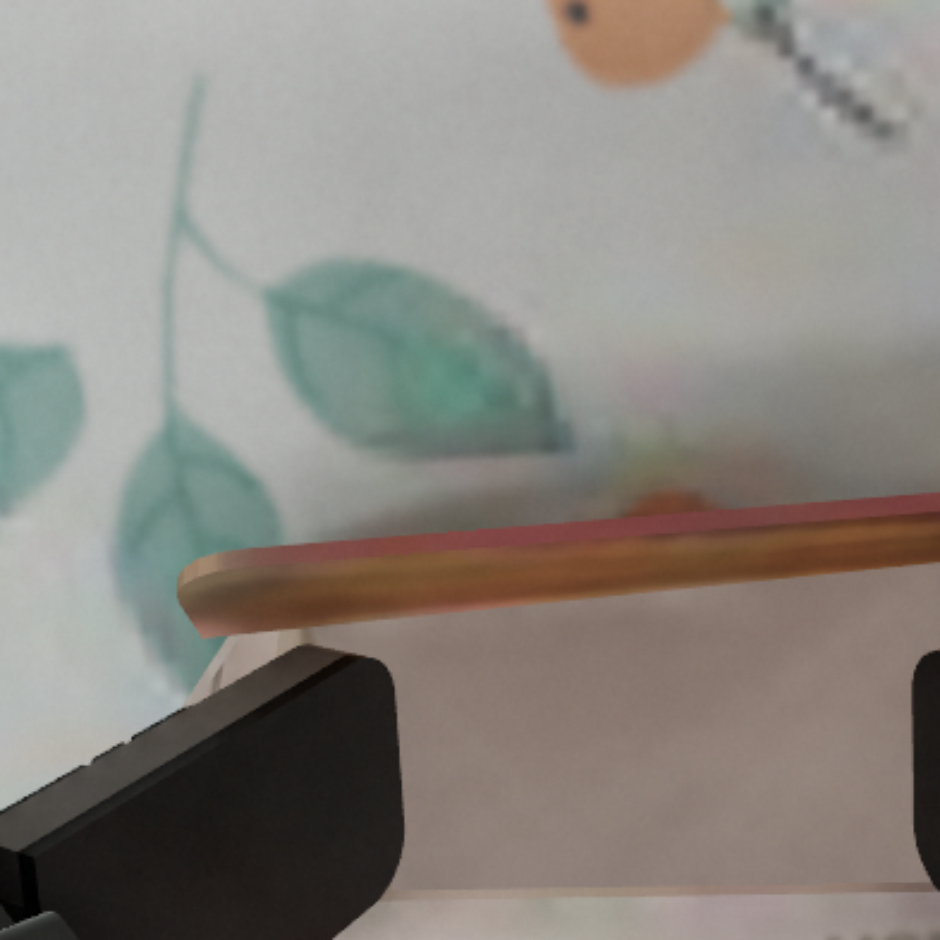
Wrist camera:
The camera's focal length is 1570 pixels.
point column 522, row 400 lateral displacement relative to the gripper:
Left: 19 mm
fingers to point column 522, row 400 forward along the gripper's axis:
71 mm
